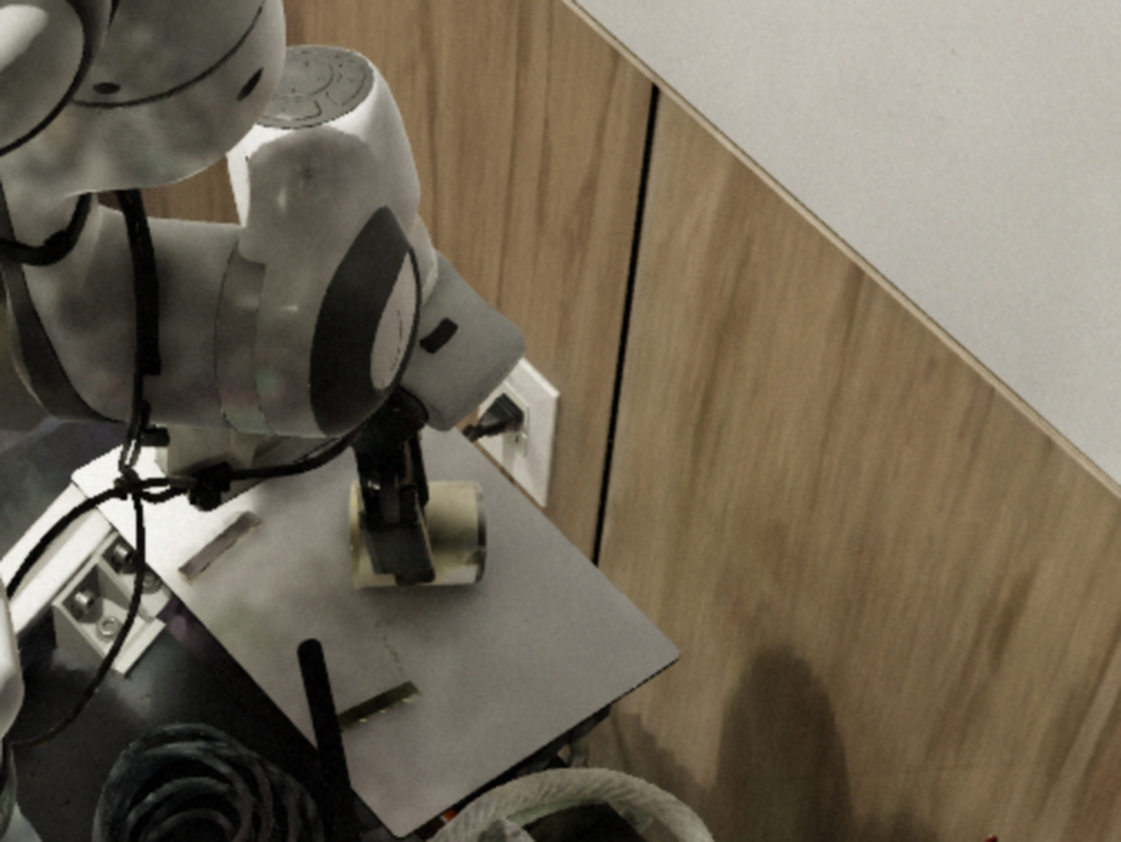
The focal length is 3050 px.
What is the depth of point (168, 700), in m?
1.696
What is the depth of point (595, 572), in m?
1.707
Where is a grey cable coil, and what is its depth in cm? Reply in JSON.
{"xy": [130, 769], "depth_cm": 164.1}
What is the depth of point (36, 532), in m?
1.711
